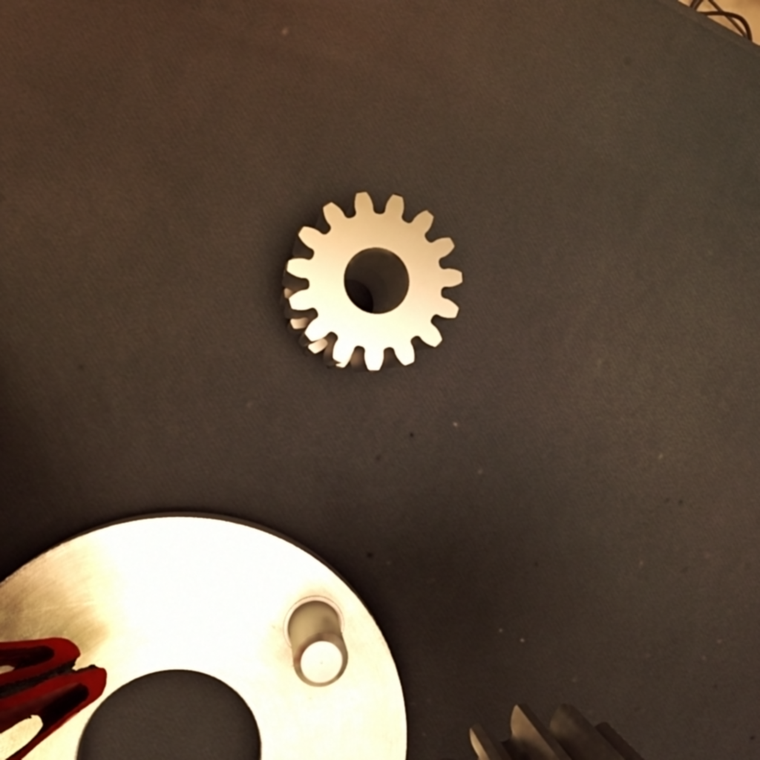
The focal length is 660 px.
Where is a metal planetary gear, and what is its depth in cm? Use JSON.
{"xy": [383, 331], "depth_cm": 15.4}
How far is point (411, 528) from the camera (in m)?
0.208
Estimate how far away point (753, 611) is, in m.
0.229
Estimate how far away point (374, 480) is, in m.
0.206
